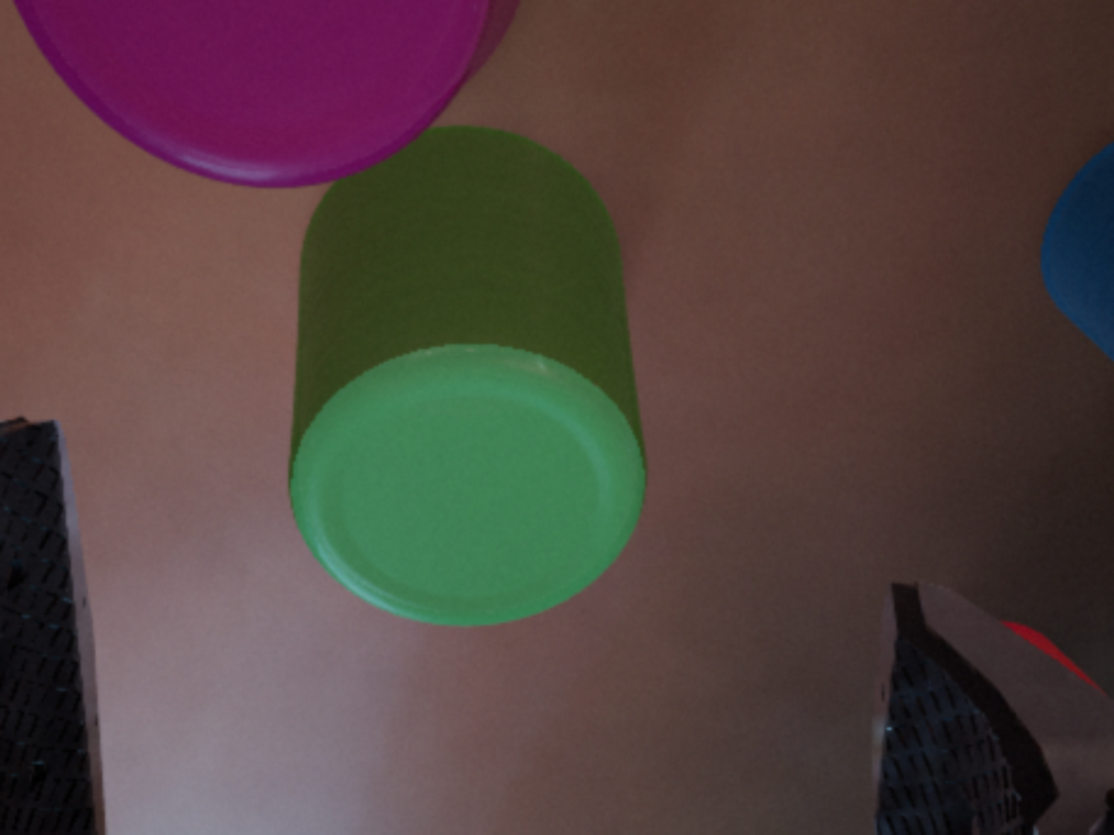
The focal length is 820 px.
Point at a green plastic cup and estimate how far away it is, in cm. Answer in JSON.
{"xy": [418, 430], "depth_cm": 11.9}
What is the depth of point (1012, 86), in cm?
18.3
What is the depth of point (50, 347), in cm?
20.3
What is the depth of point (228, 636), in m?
0.25
